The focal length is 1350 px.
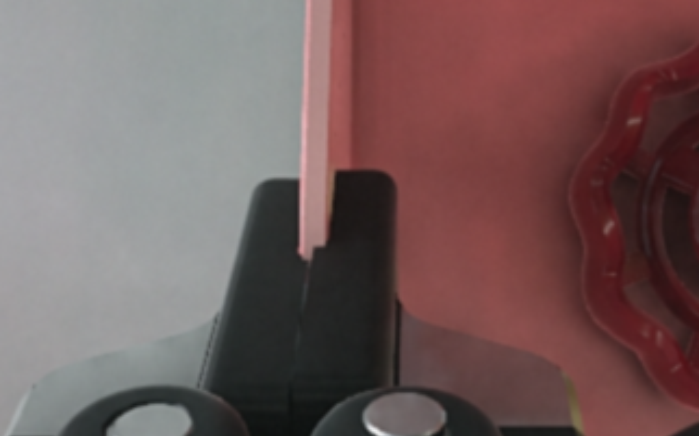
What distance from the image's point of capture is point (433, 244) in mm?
170

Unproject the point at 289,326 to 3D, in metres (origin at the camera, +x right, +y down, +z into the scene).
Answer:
(-0.004, 0.008, 0.097)

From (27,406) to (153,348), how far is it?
0.010m

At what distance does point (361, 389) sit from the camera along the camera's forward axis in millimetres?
89

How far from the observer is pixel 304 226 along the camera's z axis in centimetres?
10.6

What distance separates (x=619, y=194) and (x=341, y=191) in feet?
0.221

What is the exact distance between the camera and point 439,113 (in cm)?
17.2

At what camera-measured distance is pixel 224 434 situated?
0.081 metres

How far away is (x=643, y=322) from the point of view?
160mm

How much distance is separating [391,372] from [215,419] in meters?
0.016

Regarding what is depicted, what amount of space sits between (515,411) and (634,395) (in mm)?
84

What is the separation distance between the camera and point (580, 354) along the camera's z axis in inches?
6.71

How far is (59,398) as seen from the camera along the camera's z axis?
0.311 ft

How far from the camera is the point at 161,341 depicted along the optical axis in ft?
0.332

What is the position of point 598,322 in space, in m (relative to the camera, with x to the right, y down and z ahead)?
(0.030, 0.013, 0.164)

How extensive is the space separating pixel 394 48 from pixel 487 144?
0.056 ft

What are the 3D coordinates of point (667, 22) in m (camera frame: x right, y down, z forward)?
(0.042, -0.026, 0.174)
